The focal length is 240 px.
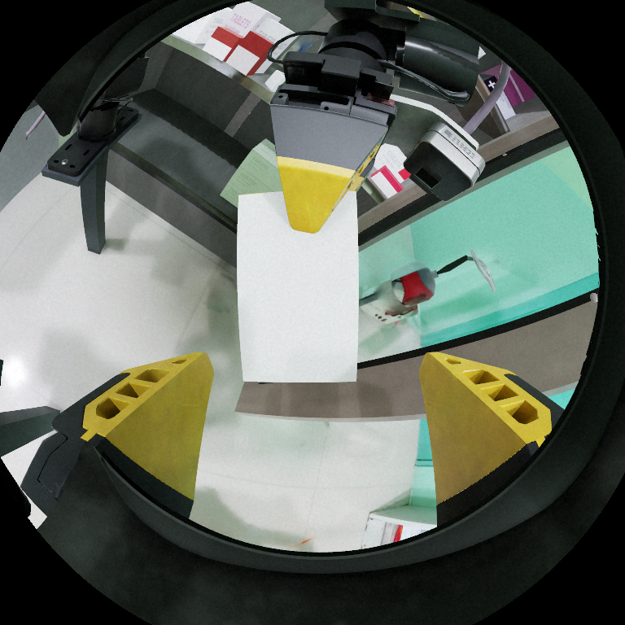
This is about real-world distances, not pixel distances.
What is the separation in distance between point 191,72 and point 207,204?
1.926 ft

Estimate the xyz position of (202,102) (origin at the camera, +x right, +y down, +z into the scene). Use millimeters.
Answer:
(-409, -777, 591)

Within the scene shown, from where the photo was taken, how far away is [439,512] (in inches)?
2.48

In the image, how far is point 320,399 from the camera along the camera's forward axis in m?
0.311

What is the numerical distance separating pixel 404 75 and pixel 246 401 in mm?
544

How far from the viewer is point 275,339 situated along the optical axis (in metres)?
0.127

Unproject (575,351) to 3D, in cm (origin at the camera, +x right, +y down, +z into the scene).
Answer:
(20.5, 3.1, 10.6)

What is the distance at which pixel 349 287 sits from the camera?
123mm

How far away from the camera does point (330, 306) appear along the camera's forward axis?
125mm

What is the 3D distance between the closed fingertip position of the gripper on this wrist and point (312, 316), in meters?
0.033

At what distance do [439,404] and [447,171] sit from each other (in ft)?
0.419

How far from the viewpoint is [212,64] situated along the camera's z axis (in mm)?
285

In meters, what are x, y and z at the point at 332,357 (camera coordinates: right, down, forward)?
(0.011, 0.024, 0.128)

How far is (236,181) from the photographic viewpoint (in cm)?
56.5

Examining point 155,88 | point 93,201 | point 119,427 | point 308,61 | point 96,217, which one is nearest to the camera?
point 119,427

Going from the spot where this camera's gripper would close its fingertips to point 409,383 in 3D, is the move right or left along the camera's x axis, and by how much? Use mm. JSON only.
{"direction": "right", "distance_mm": 98}

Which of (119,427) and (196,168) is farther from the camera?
(196,168)

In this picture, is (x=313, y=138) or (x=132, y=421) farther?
(x=313, y=138)

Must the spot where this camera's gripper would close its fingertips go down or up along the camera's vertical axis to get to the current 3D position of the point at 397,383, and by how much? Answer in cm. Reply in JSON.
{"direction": "down", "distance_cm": 5.3}

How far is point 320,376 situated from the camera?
0.424 ft

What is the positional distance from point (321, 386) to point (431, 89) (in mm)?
357

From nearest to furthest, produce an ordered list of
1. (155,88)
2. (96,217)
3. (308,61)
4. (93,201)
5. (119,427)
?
(119,427) < (308,61) < (93,201) < (96,217) < (155,88)

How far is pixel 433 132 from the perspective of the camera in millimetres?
100

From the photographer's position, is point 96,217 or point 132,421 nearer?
point 132,421

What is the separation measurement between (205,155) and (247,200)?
0.729 metres

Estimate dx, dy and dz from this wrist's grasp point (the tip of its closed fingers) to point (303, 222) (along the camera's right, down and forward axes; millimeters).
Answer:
(-5, -66, 17)

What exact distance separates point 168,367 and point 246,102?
3.023 ft
